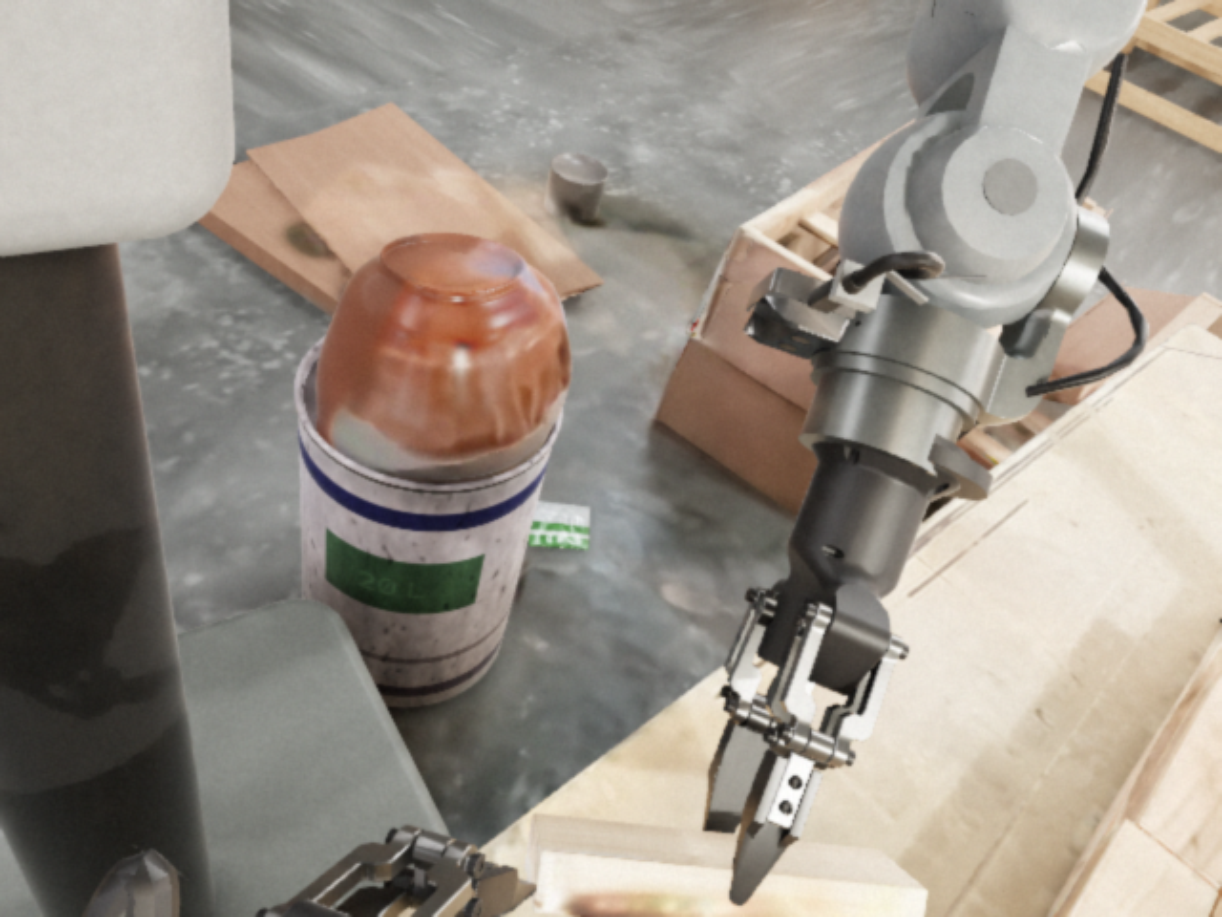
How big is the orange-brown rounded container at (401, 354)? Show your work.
Real size ≈ 29.6 cm
Edges: (407, 481), (488, 238)
Apparent size = √((488 - 407)² + (481 - 238)²) = 256 px
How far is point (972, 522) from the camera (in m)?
0.73
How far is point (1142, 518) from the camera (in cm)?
78.1
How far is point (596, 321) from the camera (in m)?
2.12
